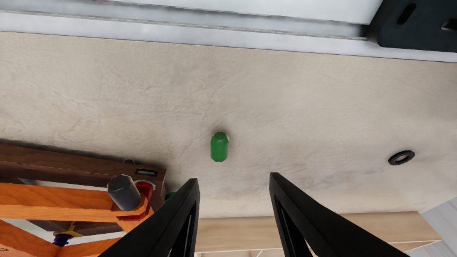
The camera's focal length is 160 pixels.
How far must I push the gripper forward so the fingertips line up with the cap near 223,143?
5.4cm along the approach axis.
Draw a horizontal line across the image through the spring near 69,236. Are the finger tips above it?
Yes.
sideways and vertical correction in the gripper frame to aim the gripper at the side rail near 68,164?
Move the gripper 14.8cm to the left and 2.2cm down.
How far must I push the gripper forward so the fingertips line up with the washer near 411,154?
8.6cm along the approach axis.
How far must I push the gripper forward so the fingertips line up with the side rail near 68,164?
5.0cm along the approach axis.
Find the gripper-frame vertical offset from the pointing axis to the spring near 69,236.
The up/down move of the end effector in its own frame that lines it up with the spring near 69,236 is 18.2cm down.
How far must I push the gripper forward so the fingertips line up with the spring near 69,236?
8.5cm along the approach axis.
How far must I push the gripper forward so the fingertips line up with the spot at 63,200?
2.2cm along the approach axis.
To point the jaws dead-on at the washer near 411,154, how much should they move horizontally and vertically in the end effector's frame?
The in-plane displacement from the gripper axis to the washer near 411,154 amounts to 21.5cm to the right and 3.9cm down.
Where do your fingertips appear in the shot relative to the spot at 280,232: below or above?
The fingertips appear above the spot at 280,232 in the shot.
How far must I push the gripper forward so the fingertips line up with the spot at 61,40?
4.3cm along the approach axis.
